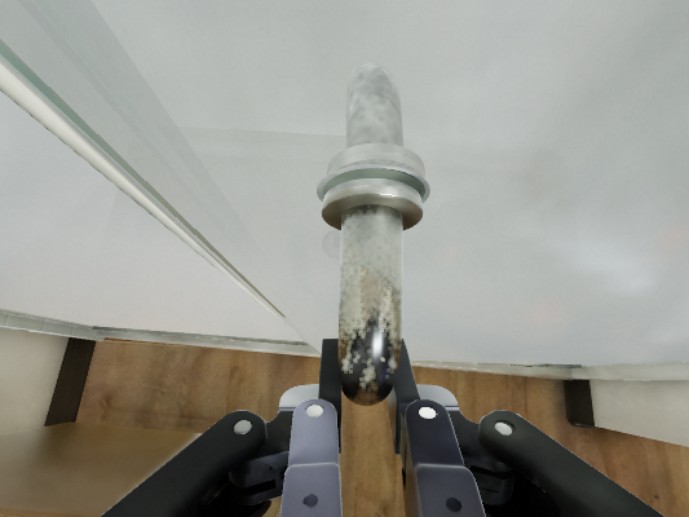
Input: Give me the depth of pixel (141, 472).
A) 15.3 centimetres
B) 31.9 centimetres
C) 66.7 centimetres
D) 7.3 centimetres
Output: C) 66.7 centimetres
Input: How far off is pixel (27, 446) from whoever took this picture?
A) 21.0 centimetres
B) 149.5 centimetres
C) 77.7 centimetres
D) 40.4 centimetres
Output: C) 77.7 centimetres
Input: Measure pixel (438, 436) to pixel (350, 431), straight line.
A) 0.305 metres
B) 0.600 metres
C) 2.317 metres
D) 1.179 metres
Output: D) 1.179 metres
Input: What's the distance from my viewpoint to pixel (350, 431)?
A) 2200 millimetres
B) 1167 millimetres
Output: B) 1167 millimetres
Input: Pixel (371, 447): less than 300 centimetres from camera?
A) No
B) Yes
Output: B) Yes
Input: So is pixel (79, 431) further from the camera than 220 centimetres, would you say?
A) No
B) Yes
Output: A) No
